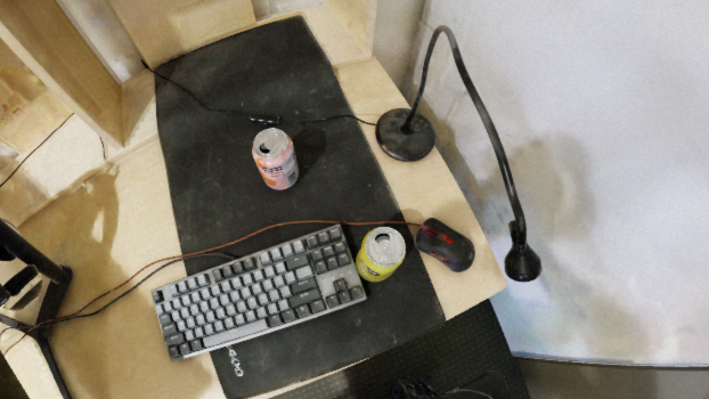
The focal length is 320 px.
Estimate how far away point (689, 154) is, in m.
0.295
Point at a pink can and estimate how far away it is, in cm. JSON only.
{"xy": [280, 153], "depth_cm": 46.4}
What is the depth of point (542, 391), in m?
1.037
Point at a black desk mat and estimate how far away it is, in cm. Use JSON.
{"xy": [217, 168], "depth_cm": 59.0}
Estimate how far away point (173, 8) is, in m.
0.529
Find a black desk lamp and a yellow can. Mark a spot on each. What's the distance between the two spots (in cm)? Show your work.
Black desk lamp: at (408, 138), depth ≈ 58.3 cm
Yellow can: at (371, 259), depth ≈ 42.3 cm
Difference across the image ≈ 24.1 cm
Depth difference = 58.3 − 42.3 = 16.0 cm
Distance = √(difference across the image² + depth difference²) = √(24.1² + 16.0²) = 28.9 cm
